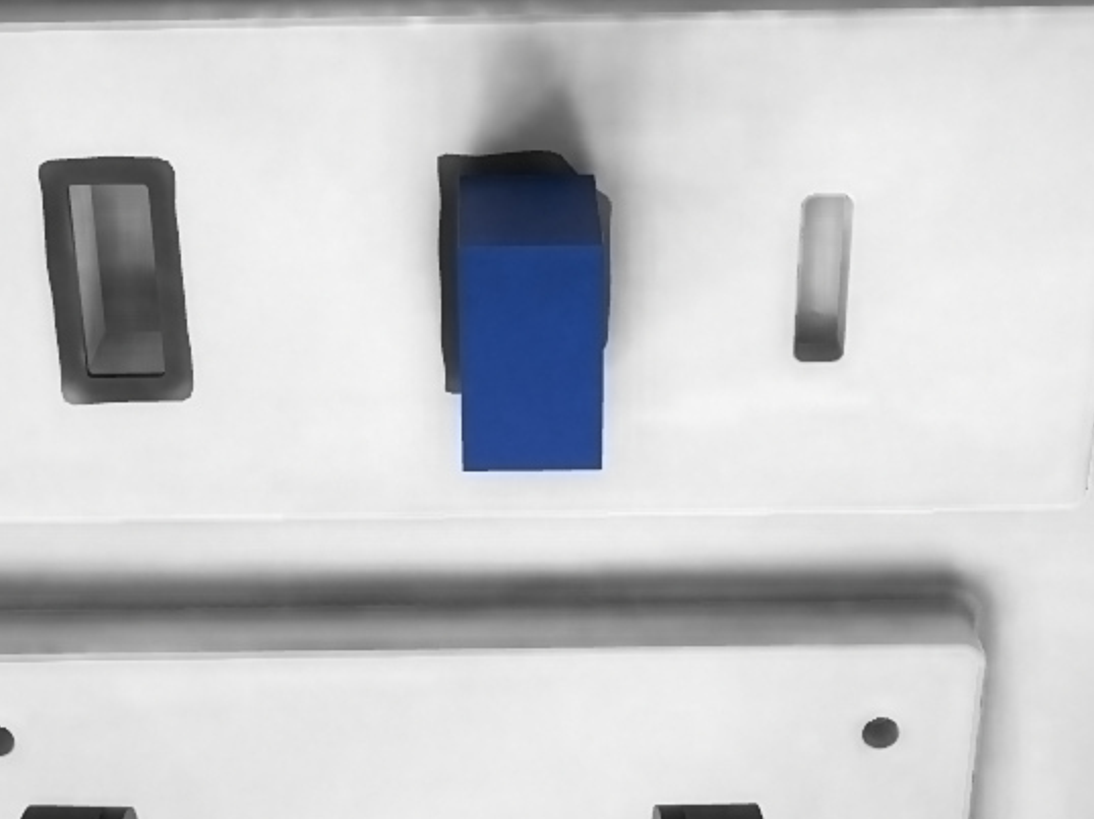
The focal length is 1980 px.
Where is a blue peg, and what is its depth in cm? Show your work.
Position in the image: (550, 299)
Endpoints: (530, 174), (530, 470)
Span in pixels = 470 - 174 = 296 px
Physical span ≈ 2.6 cm
Distance = focal length * physical span / span in pixels = 1980 * 2.6 / 296 = 17.4 cm
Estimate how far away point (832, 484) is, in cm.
19.0
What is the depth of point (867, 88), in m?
0.173
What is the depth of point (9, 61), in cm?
17.3
